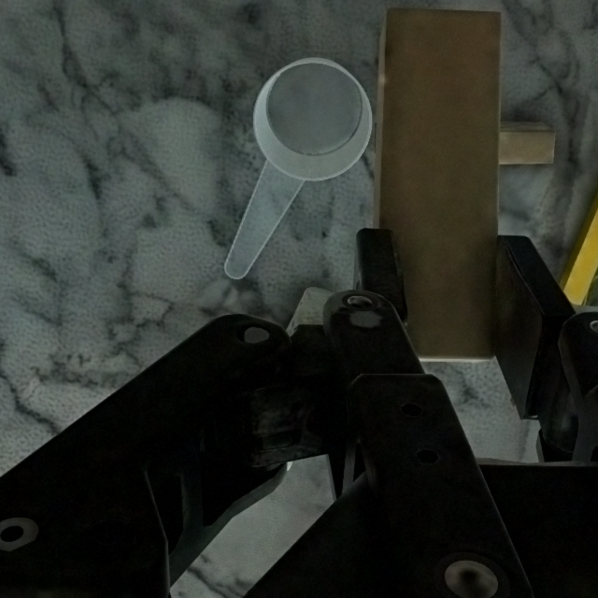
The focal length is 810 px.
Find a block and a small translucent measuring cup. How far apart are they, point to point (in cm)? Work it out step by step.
Block: pixel (460, 188), depth ≈ 16.9 cm
Small translucent measuring cup: pixel (325, 125), depth ≈ 36.3 cm
Gap across the image ≈ 6.1 cm
Depth gap = 36.3 − 16.9 = 19.4 cm
Straight-line distance = √(gap across the image² + depth gap²) = √(6.1² + 19.4²) = 20.3 cm
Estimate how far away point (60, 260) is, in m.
0.387
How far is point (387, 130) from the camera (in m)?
0.170
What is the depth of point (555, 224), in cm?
38.1
